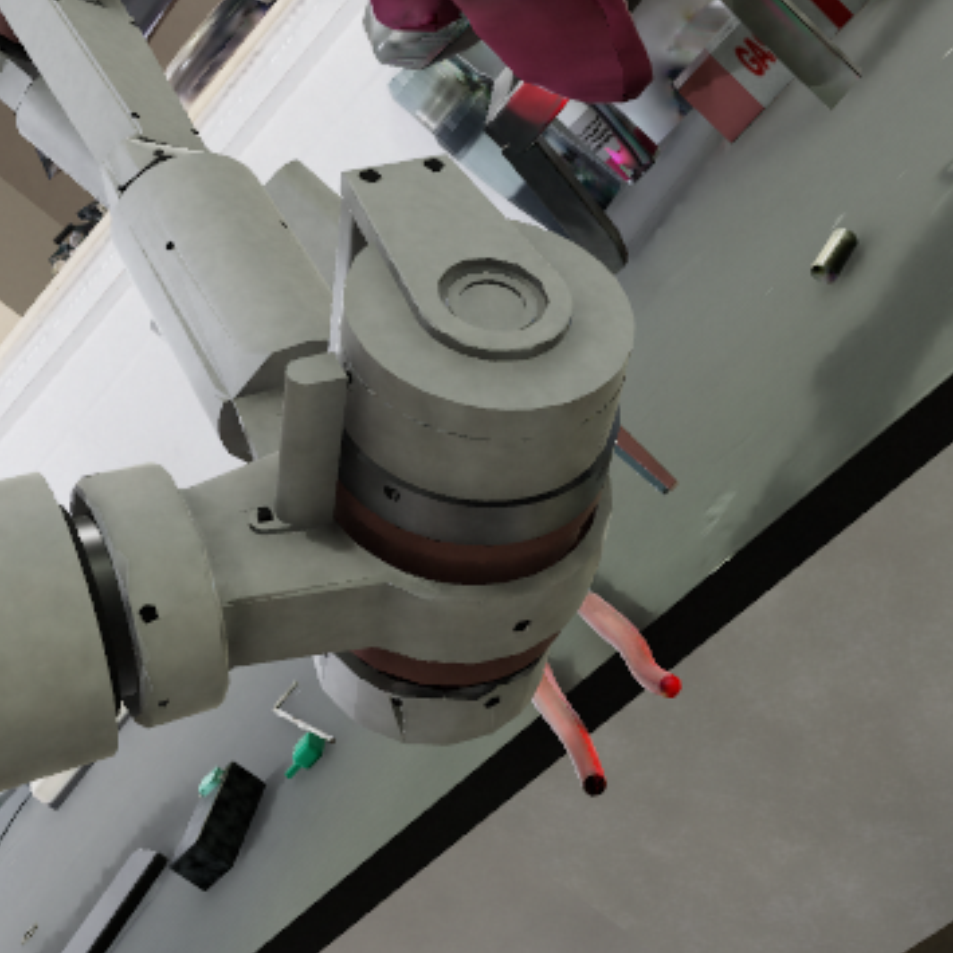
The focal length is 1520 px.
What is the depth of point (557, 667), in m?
0.700
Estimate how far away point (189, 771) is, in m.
1.160
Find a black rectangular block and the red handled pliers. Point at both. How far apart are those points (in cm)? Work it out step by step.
Black rectangular block: at (205, 868), depth ≈ 89.3 cm
Red handled pliers: at (599, 610), depth ≈ 66.6 cm
Difference in the image plane ≈ 29.7 cm
Depth difference = 89.3 − 66.6 = 22.7 cm
Straight-line distance = √(difference in the image plane² + depth difference²) = √(29.7² + 22.7²) = 37.4 cm
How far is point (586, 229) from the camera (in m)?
1.146
